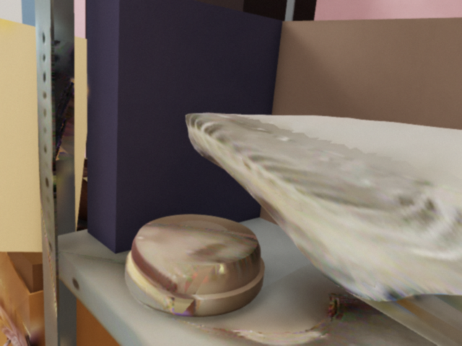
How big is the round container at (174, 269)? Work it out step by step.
Actual span ≈ 13.2 cm
Edge pixels: (125, 260), (264, 270)
Span in pixels = √((264 - 125)² + (270 - 260)²) = 139 px
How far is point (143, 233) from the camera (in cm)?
37.4
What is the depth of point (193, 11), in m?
0.413
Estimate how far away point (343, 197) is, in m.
0.234
